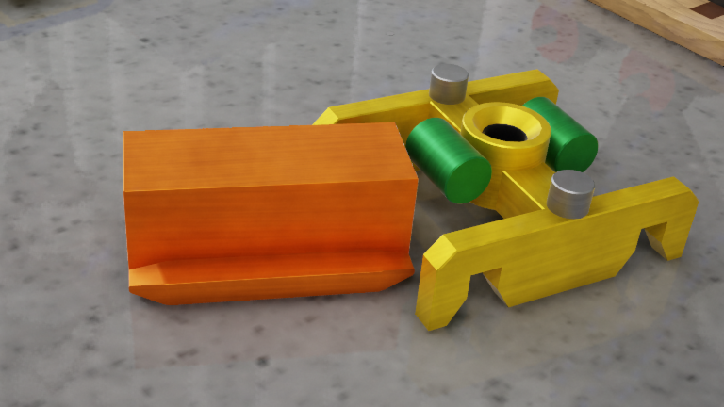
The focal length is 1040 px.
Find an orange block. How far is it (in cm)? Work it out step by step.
Position in the image: (281, 215)
Endpoints: (125, 218), (414, 209)
Size in the image = √((414 - 125)² + (218 - 209)²) = 289 px
Physical size ≈ 6.0 cm
Distance = focal length × physical size / size in the image = 1040 × 6.0 / 289 = 21.6 cm
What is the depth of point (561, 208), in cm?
21.4
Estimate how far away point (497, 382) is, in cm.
20.3
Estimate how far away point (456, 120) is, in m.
0.244
